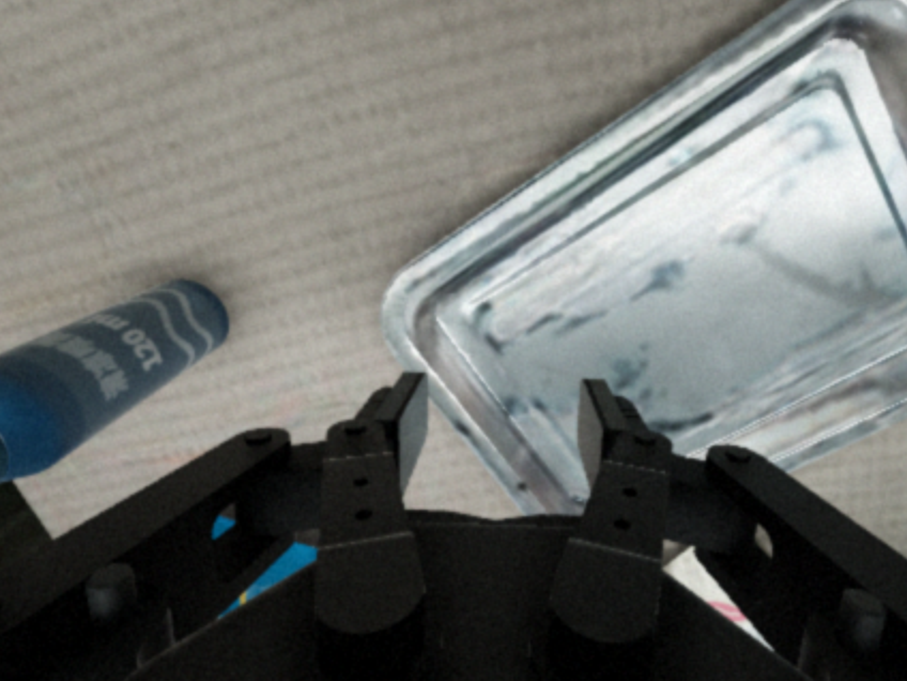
distance, fingertips to the blue bottle at (127, 341) (centimeters) = 15.3
TCP delta to the point at (103, 358) (centimeters) = left: 14.6, up: 0.5, forward: 3.4
the point at (80, 335) lateral side vs the fingertips = left
the point at (608, 165) separation from fingertips (centimeters) = 11.1
the point at (80, 335) distance along gripper axis (centimeters) = 3.7
